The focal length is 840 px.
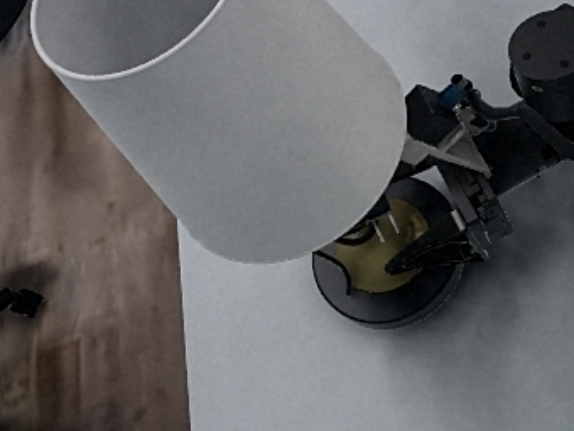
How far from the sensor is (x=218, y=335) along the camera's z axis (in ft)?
2.48

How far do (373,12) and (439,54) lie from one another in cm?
9.4

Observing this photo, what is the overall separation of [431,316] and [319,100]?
0.979 ft

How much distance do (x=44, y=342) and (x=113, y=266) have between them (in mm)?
205

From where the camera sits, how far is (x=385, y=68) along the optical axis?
1.662ft

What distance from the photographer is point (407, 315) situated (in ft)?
2.17

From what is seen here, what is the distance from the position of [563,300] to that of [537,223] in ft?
0.22

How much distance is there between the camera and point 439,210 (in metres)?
0.68

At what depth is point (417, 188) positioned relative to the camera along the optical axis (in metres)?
0.70

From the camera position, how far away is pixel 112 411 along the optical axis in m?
1.71

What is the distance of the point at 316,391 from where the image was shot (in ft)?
2.27

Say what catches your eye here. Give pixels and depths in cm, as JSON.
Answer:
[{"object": "table lamp", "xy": [130, 27], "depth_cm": 49.9}]

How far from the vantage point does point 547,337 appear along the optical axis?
626mm

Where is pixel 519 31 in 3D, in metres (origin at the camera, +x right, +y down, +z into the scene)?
(0.159, -0.126, 0.553)

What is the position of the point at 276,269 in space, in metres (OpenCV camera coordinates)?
(-0.008, 0.047, 0.755)
